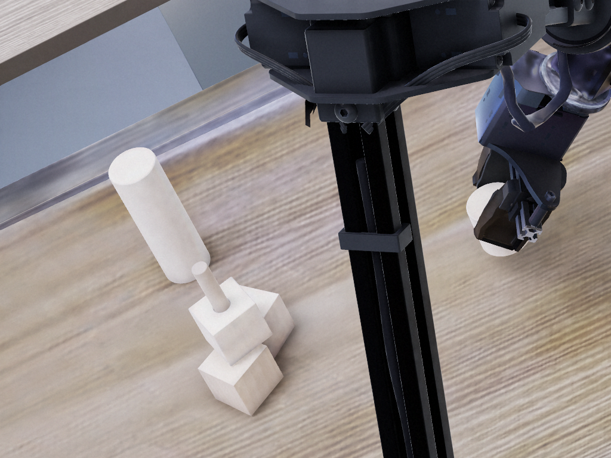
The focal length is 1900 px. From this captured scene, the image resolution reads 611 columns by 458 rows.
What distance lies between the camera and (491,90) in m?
0.985

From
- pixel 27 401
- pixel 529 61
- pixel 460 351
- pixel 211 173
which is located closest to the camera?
pixel 529 61

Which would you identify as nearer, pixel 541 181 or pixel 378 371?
pixel 378 371

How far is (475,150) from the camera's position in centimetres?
114.1

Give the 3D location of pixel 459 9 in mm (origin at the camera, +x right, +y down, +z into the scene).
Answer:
(53, -76, 659)

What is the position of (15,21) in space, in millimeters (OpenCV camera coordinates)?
(-175, -125, 1148)

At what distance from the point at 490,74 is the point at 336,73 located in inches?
2.12

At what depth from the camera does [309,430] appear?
40.94 inches

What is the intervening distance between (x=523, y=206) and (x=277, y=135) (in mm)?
260

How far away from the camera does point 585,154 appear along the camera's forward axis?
111.0 cm

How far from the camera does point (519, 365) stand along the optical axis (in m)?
1.022

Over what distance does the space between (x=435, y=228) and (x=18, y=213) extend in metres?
0.290

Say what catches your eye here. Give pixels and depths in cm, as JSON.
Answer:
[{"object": "wooden stick", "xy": [210, 288], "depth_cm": 102.4}, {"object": "wooden cube", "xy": [241, 378], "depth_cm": 104.2}, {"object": "tall wooden cylinder", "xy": [166, 228], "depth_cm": 111.2}]

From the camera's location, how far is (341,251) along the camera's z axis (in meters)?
1.122

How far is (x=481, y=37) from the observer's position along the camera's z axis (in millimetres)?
660

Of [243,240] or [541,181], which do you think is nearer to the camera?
[541,181]

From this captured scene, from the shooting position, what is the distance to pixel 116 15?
1.130 meters

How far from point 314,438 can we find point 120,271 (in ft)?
0.663
